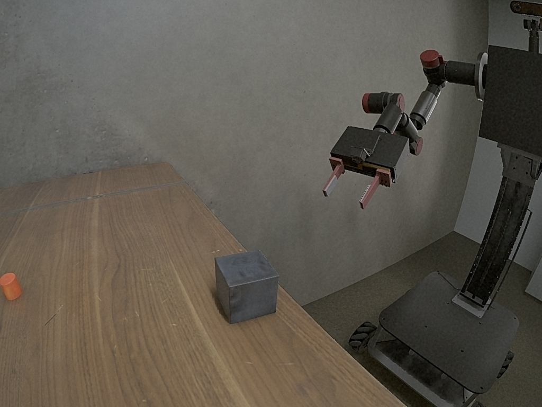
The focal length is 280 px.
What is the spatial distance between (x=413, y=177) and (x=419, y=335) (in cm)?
103.5

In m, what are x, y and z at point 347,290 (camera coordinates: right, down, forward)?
(0.467, 0.529, 1.625)

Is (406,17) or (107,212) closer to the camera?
(107,212)

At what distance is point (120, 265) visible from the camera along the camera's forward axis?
34.2 cm

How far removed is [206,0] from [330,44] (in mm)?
515

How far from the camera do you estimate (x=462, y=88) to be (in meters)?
1.643

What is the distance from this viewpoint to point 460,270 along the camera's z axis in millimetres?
1795

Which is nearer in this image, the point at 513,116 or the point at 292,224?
the point at 513,116

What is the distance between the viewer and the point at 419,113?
2.705ft

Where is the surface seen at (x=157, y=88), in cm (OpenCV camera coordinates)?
(-33.4, -33.9, 74.1)

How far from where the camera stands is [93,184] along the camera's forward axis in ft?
2.051

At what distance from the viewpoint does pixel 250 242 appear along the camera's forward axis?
113.0cm

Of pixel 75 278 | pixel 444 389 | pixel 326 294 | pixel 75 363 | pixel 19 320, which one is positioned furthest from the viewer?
pixel 326 294

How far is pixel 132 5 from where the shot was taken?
1.959 ft

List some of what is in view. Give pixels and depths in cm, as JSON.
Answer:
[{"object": "dark gray block", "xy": [255, 285], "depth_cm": 26.2}, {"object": "orange cap", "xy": [7, 284], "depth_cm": 22.9}]

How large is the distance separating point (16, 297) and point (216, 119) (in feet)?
2.485

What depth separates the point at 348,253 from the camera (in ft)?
4.977

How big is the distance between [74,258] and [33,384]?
8.53 inches
